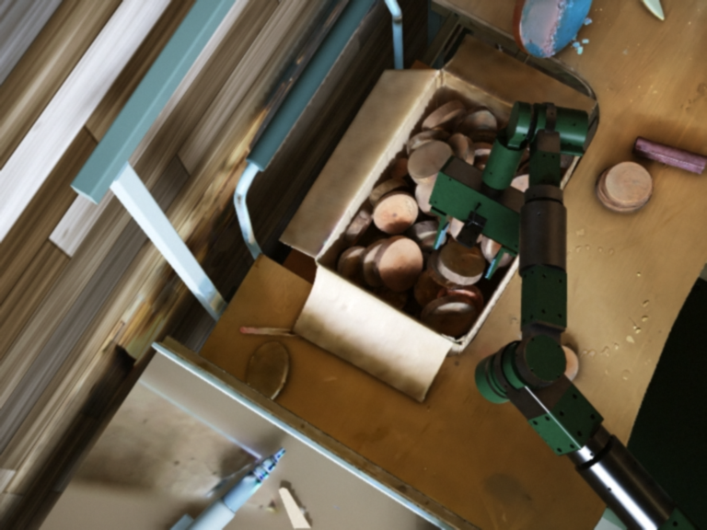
Which one is more distant from the lens: the purple cylinder near [697, 163] or pixel [293, 162]? -> Pixel [293, 162] is the farther one.
How far into the scene is the wooden disc near [462, 259], counting from the camera? -> 5.6 ft from the camera.
Estimate the distance from the camera to pixel [104, 280]. -> The camera is 5.1 ft from pixel [104, 280].
